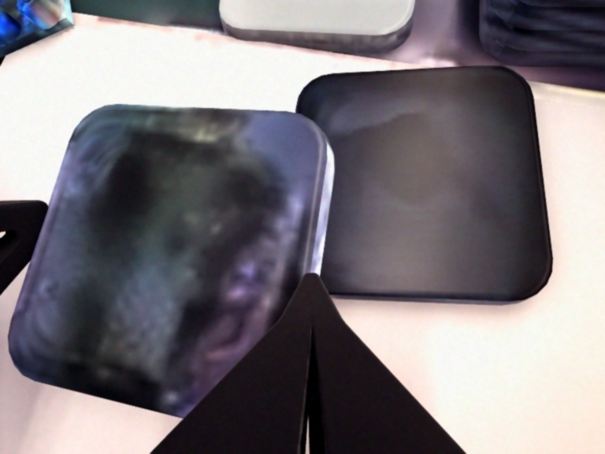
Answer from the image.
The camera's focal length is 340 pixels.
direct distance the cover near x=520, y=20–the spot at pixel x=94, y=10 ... 26.5cm
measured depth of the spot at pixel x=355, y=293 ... 15.3cm
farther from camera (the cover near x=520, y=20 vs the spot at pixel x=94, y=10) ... The spot at pixel x=94, y=10
